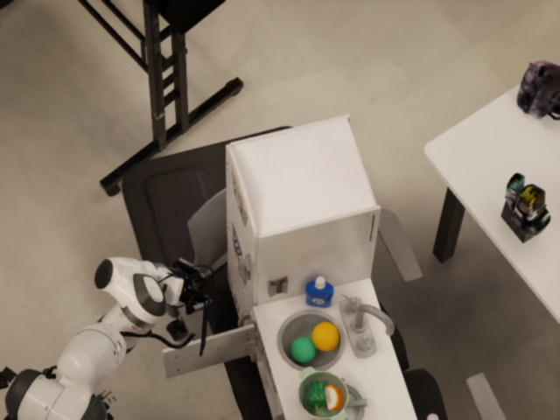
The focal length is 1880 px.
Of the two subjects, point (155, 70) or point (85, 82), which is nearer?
point (155, 70)

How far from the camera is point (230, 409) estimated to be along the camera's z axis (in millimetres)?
5408

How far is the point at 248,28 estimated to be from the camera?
596.2 cm

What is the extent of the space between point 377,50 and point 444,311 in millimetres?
907

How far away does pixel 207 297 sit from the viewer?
437.1cm

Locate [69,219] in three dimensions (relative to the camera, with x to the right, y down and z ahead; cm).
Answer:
(-63.4, 2.8, 566.1)

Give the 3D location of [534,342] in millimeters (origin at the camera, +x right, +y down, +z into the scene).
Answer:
(746, 389, 5513)

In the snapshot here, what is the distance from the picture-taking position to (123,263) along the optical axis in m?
4.170

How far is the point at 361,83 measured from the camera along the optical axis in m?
5.882

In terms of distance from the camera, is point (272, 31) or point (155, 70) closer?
point (155, 70)

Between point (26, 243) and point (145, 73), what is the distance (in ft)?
2.222

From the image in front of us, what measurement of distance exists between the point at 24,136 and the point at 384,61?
1.148 metres

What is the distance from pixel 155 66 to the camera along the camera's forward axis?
17.129 feet

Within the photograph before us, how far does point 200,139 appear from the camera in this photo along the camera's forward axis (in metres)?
5.786

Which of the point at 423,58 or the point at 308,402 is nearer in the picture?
the point at 308,402

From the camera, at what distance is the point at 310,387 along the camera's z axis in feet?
14.527

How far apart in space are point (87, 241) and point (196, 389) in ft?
1.898
